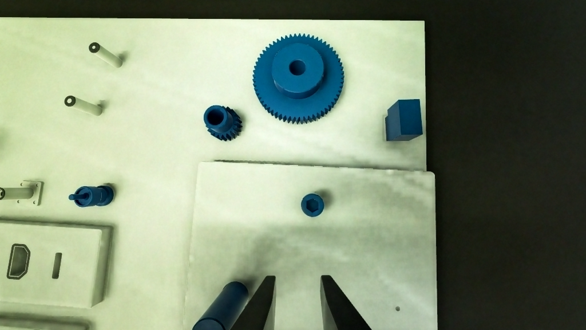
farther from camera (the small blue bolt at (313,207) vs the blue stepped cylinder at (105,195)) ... The blue stepped cylinder.
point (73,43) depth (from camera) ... 17 cm.
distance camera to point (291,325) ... 13 cm.
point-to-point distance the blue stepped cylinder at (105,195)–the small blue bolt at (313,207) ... 14 cm.
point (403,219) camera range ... 13 cm.
